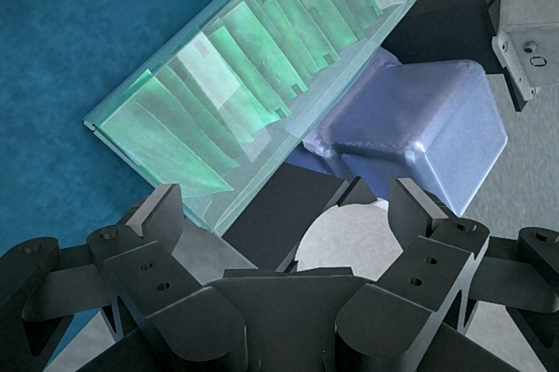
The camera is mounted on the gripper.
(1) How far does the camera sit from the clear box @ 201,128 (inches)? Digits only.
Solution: 8.0
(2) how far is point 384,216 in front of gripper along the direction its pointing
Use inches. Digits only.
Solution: 8.5
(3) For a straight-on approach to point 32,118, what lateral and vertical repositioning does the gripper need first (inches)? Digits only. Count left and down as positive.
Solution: 6.8, -0.6
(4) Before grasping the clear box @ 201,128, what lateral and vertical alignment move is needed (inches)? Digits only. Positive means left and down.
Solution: 1.8, -0.7
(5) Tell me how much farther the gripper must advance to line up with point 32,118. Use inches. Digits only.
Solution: 3.8
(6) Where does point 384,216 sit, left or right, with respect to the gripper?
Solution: right
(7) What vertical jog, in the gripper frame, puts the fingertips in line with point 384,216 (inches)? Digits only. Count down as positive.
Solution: 4.8
